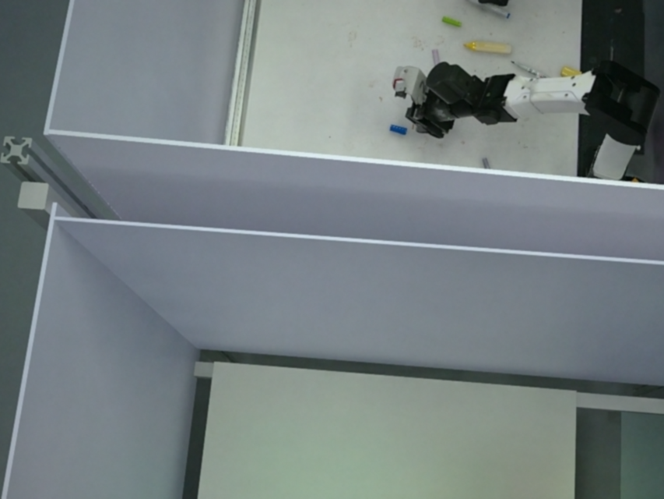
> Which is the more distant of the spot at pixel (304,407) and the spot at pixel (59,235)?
the spot at pixel (304,407)
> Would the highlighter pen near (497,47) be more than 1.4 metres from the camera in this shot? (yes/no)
yes
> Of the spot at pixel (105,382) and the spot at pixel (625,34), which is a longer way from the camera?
the spot at pixel (625,34)
